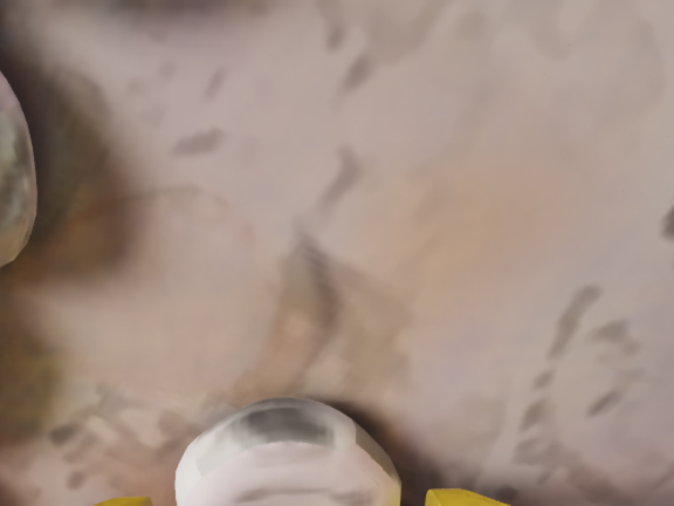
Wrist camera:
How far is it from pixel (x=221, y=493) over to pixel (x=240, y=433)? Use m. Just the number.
0.008
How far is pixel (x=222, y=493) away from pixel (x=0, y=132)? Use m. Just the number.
0.051
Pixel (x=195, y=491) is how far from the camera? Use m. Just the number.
0.086
